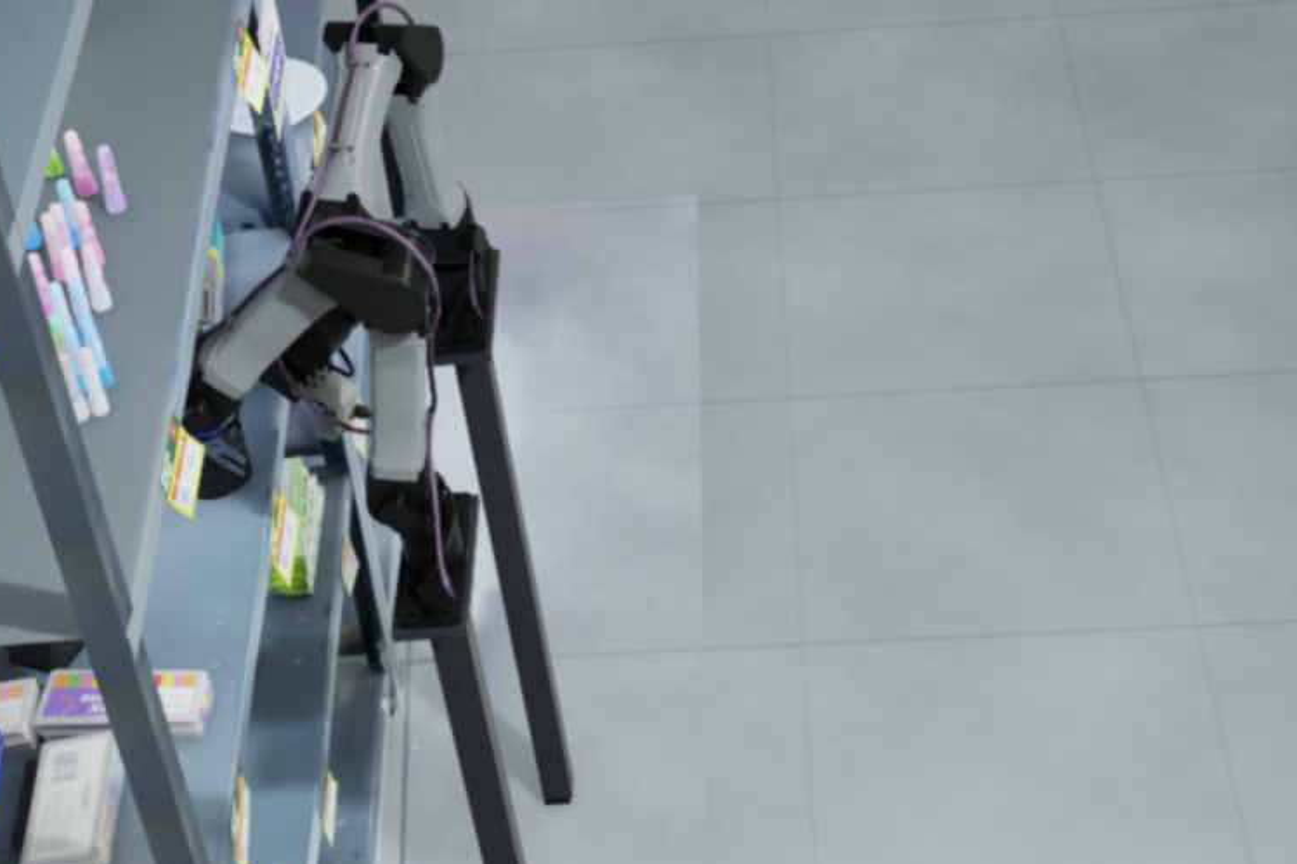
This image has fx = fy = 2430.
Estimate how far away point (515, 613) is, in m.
3.276
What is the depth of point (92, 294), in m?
2.361
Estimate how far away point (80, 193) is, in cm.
252.2
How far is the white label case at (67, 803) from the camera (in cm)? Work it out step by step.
True span: about 8.0 cm
Edge pixels: (31, 798), (110, 811)
Span in the image = sqrt((110 - 31)^2 + (811 - 798)^2) = 80 px
Depth = focal length * true span / span in the image = 2430 * 8.0 / 80 = 243.0 cm
